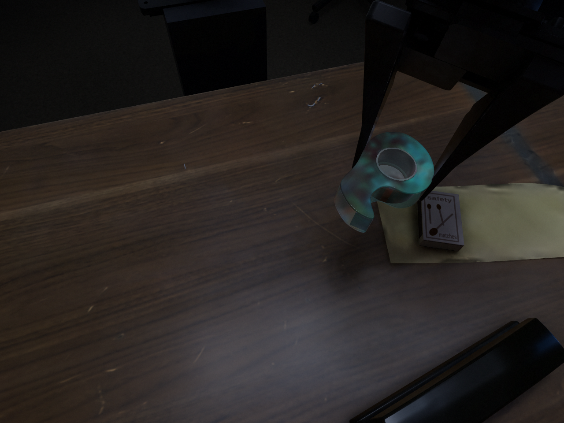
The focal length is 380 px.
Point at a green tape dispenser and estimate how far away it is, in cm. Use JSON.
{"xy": [391, 179], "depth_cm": 25.3}
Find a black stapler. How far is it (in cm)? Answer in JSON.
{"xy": [479, 393], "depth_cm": 22.6}
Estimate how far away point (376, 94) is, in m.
0.233
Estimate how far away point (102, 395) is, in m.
0.269
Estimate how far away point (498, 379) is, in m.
0.233
